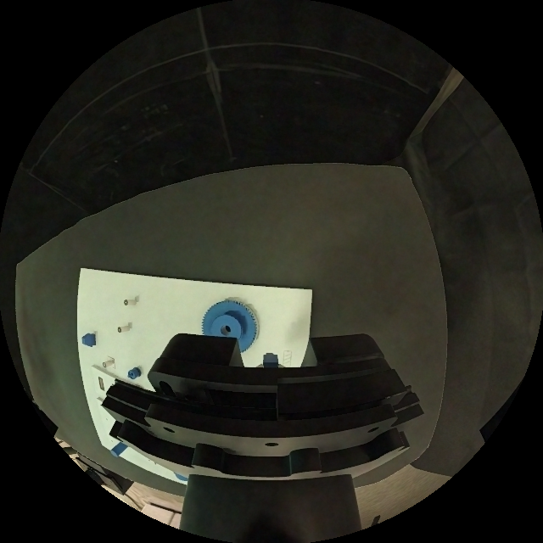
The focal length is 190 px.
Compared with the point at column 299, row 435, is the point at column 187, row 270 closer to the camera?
no
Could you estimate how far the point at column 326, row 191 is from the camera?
23.9 cm
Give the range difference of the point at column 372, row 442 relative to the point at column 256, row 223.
-20.6 cm
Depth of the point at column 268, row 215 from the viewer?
23.4 cm
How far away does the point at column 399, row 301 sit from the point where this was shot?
22.0 cm
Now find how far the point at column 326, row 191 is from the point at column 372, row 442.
26.6 cm
